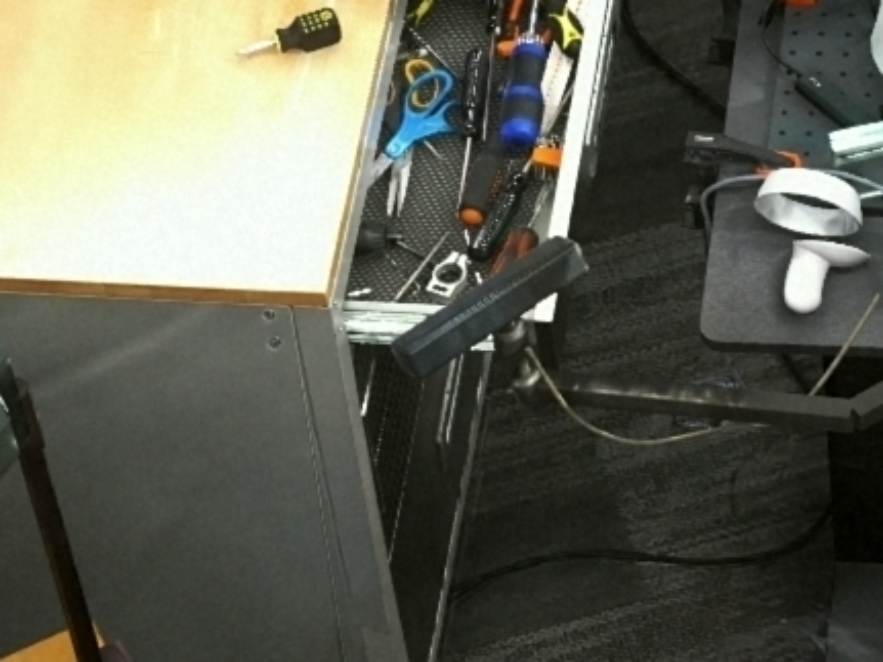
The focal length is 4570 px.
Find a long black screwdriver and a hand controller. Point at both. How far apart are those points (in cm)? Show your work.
Long black screwdriver: pixel (474, 72), depth ≈ 430.4 cm
Hand controller: pixel (808, 185), depth ≈ 409.4 cm
Difference in the image plane ≈ 32.0 cm
Depth difference = 430.4 − 409.4 = 21.0 cm
Straight-line distance = √(difference in the image plane² + depth difference²) = √(32.0² + 21.0²) = 38.3 cm
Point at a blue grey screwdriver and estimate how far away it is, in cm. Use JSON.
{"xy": [515, 119], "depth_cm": 424.2}
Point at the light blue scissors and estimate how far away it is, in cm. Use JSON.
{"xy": [414, 126], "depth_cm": 427.4}
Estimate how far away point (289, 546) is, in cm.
429.2
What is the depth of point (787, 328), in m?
4.098
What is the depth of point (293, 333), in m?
4.054
